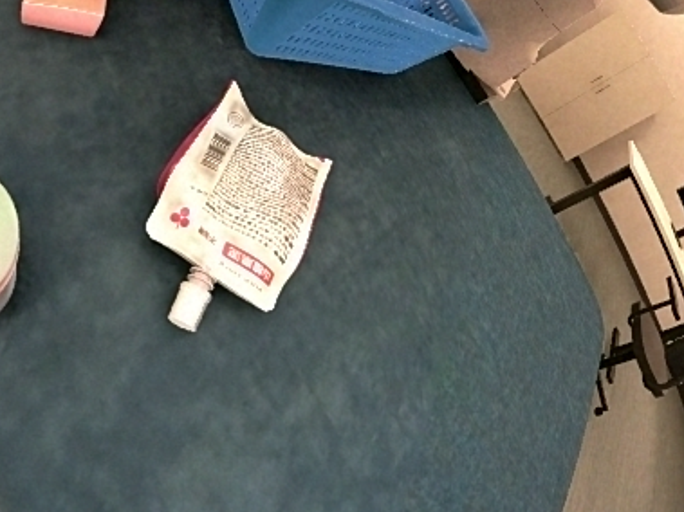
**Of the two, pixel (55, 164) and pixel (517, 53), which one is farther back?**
The more distant is pixel (517, 53).

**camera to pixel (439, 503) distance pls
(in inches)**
The depth is 10.7 inches.

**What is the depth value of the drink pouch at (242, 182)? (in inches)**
Its depth is about 8.9 inches.

